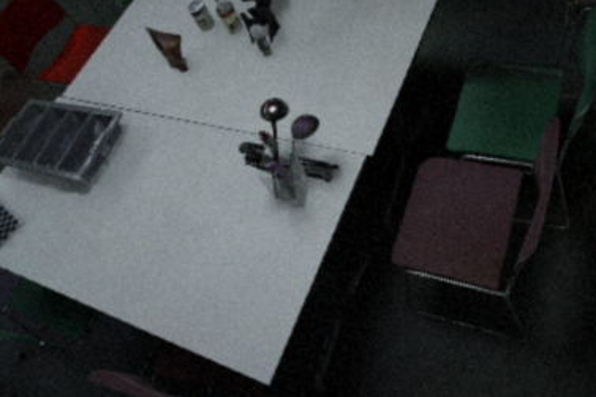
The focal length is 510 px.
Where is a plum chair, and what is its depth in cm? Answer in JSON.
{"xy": [443, 217], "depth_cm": 176.4}
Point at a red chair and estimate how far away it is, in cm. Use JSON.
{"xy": [40, 8], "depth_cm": 292.5}
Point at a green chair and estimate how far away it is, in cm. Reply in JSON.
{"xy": [494, 89], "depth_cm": 197.6}
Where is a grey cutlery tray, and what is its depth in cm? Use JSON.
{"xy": [64, 141], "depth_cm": 203.6}
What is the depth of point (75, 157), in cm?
195.1
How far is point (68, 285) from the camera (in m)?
1.718
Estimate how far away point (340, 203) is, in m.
1.576
